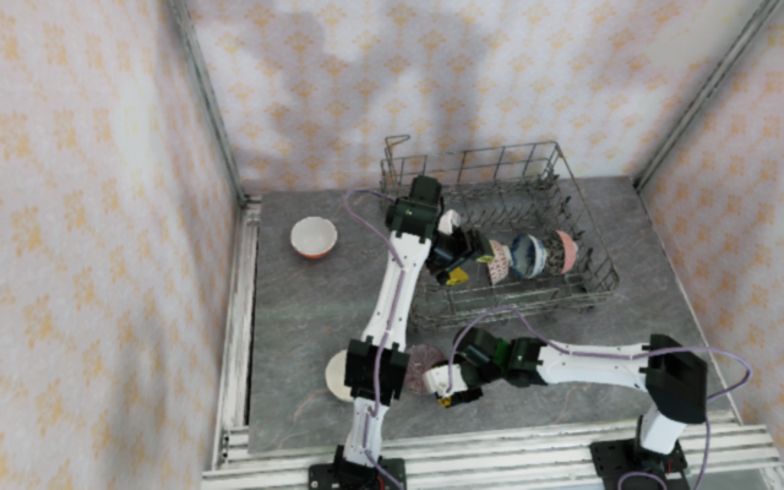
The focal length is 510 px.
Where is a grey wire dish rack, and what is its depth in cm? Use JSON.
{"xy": [544, 184], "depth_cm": 146.3}
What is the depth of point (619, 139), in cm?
141.4
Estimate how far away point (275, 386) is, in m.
1.148
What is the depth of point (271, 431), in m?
1.095
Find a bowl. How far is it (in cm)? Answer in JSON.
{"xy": [315, 235], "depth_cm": 135.4}
